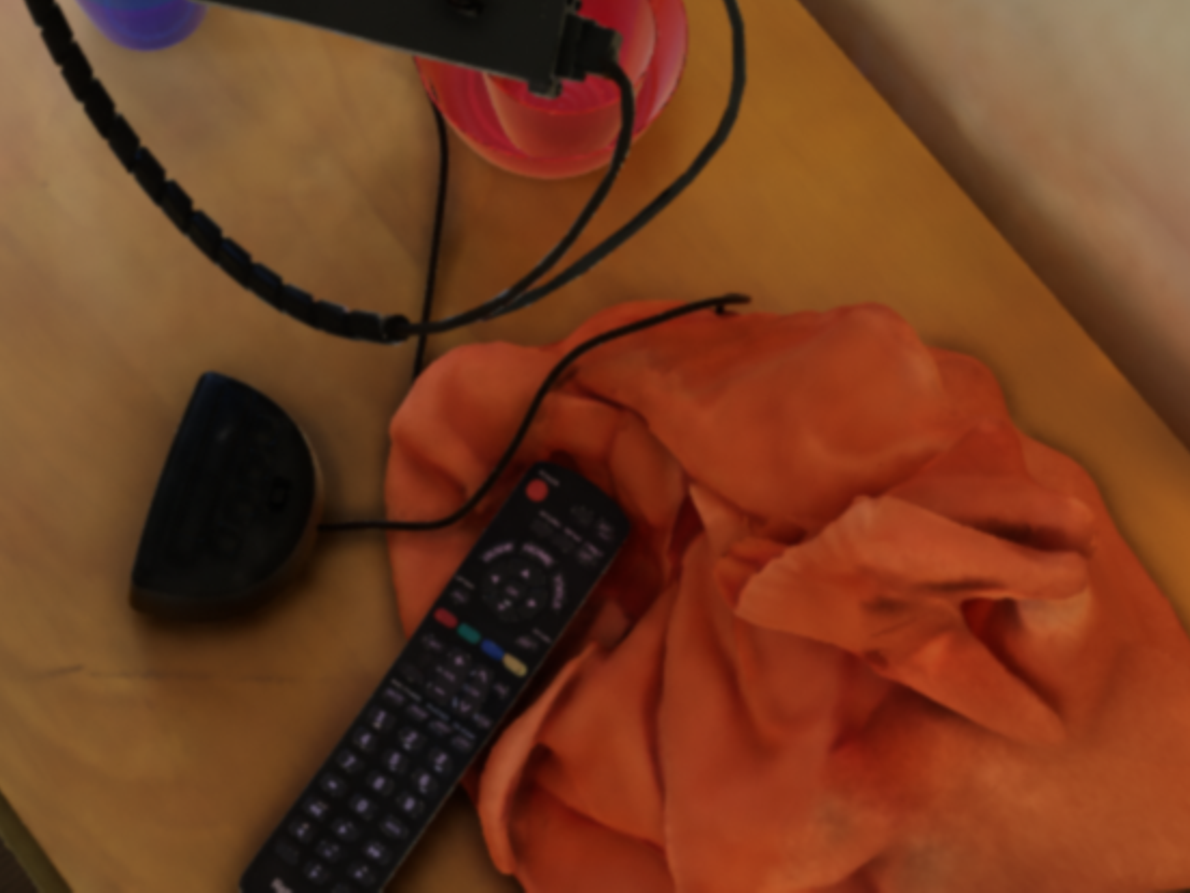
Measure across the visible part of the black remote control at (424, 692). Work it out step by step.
Physical size ≈ 4.9 cm
Edge pixels: (390, 668), (488, 737)
Apparent size = √((488 − 390)² + (737 − 668)²) = 120 px
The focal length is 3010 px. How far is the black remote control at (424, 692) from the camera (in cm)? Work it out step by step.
Distance = focal length × physical size / apparent size = 3010 × 4.9 / 120 = 122.9 cm
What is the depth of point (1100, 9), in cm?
118.5
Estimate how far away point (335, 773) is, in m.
1.20
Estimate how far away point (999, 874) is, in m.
1.19
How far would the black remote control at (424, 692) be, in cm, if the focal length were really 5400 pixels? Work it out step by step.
Distance = focal length × physical size / apparent size = 5400 × 4.9 / 120 = 220.5 cm
